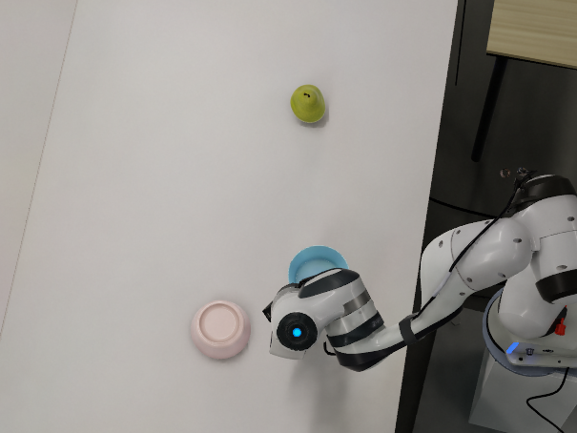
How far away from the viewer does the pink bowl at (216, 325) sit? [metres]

3.24 metres.

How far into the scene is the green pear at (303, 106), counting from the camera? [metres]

3.37 metres.

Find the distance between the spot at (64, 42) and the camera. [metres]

3.50 metres.

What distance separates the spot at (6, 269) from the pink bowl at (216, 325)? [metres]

0.45 metres.

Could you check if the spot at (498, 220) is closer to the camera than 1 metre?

No.

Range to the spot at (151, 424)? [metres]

3.23 metres.

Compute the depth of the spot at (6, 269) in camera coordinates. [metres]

3.34 metres.

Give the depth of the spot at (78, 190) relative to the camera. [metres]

3.39 metres.

